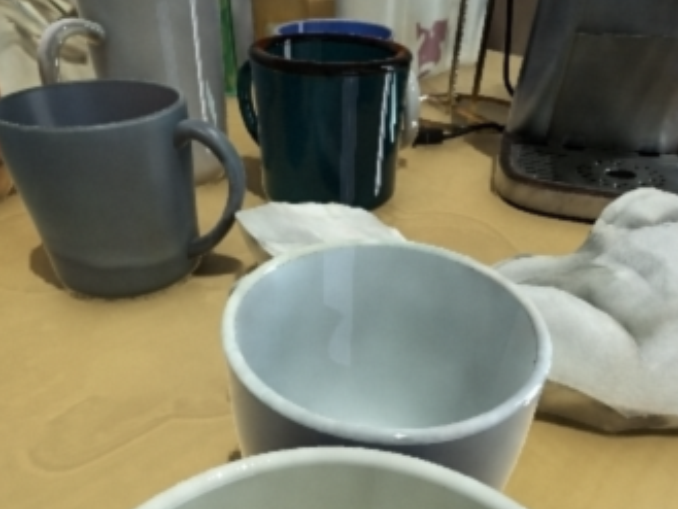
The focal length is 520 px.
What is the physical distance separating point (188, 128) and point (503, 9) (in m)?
0.88

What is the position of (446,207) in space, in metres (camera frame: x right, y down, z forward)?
(0.075, -0.024, 0.386)

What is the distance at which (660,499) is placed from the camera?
17.0 cm

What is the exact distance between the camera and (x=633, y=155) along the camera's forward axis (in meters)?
0.43

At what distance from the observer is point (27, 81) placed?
52.5cm

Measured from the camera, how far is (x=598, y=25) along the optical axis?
410 mm

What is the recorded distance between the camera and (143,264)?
26.7 centimetres

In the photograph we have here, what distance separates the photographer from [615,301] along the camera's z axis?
0.656 feet

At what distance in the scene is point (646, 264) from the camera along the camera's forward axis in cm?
20.2

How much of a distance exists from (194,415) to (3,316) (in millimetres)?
129

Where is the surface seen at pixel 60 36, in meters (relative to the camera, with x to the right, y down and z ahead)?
(-0.162, -0.117, 0.334)

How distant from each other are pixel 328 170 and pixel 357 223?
5.4 cm

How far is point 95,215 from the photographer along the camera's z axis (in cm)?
24.6
